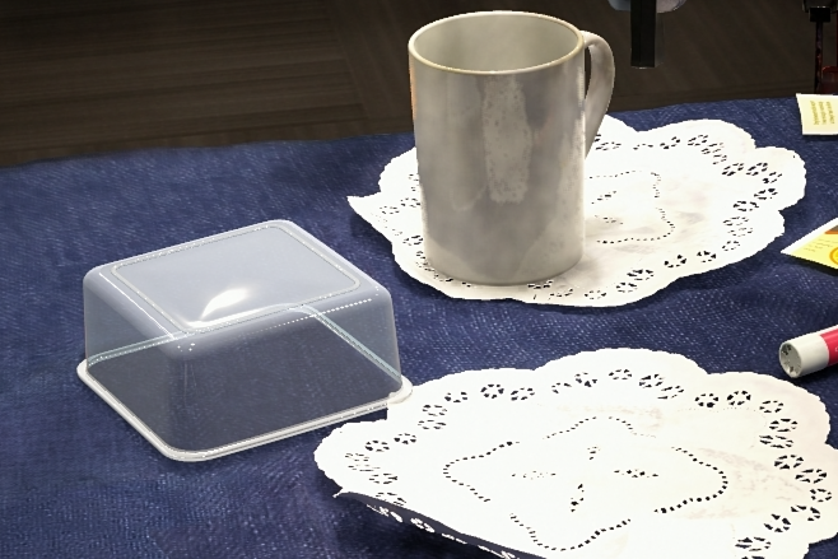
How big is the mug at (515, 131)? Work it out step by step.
Physical size ≈ 14.7 cm
Opposite edges: (507, 11), (527, 285)
Size in pixels = sqrt((527 - 507)^2 + (285 - 11)^2) = 275 px
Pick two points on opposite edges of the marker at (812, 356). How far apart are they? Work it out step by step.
Physical size ≈ 1.8 cm
Opposite edges: (805, 334), (817, 370)
Size in pixels = sqrt((817 - 805)^2 + (370 - 334)^2) = 38 px
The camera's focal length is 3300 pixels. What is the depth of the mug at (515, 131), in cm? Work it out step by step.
Distance = focal length * physical size / size in pixels = 3300 * 14.7 / 275 = 176.4 cm
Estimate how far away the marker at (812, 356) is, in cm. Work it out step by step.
Distance = focal length * physical size / size in pixels = 3300 * 1.8 / 38 = 156.3 cm
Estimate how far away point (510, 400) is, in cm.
159.0
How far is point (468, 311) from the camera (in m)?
1.692
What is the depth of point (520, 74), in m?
1.660
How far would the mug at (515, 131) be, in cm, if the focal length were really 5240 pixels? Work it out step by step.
Distance = focal length * physical size / size in pixels = 5240 * 14.7 / 275 = 280.1 cm
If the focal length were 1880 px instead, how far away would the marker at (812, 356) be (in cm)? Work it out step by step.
Distance = focal length * physical size / size in pixels = 1880 * 1.8 / 38 = 89.1 cm
